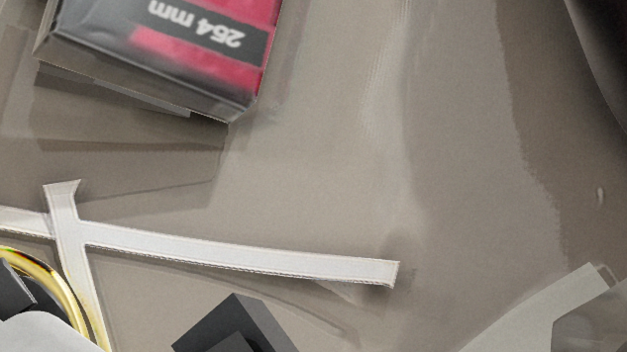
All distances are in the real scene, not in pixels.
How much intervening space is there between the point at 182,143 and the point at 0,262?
1.296 feet

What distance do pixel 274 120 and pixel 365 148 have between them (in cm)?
3.6

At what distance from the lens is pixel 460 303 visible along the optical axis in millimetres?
996

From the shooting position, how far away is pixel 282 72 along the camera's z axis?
1.037 m

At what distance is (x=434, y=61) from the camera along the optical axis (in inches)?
41.28

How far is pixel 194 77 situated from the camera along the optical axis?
39.40 inches

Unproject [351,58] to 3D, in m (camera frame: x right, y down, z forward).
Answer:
(0.014, -0.045, 1.044)

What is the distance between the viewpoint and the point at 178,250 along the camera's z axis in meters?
0.991

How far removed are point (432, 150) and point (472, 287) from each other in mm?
59

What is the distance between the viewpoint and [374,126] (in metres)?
1.030

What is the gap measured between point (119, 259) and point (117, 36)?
8.2cm

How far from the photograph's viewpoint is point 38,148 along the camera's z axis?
3.305ft

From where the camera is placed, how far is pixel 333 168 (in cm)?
101.9

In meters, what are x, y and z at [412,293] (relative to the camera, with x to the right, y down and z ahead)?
(0.036, 0.043, 0.996)

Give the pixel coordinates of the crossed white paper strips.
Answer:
(74, 236)
